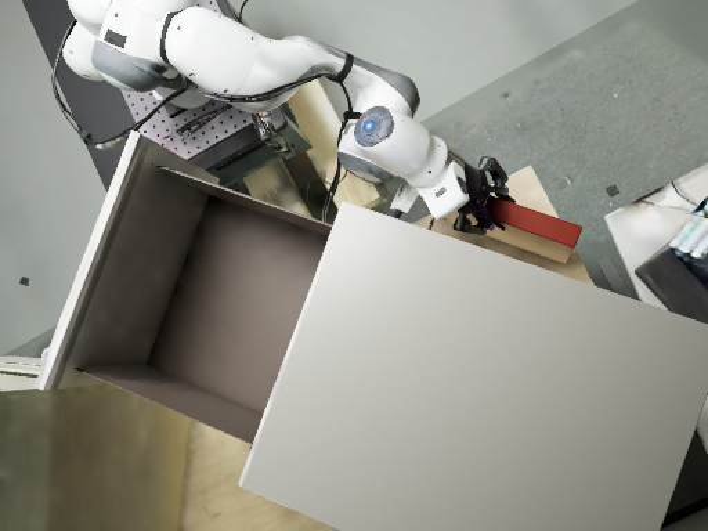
| spatial distance the light grey drawer cabinet at (389,325) to the red rectangular block at (539,235) | 51 centimeters |
| depth to the light grey drawer cabinet at (389,325) | 93 centimeters |
| the red rectangular block at (539,235) depth (from camera) | 134 centimeters |
| the surface at (369,58) distance from viewpoint | 262 centimeters |
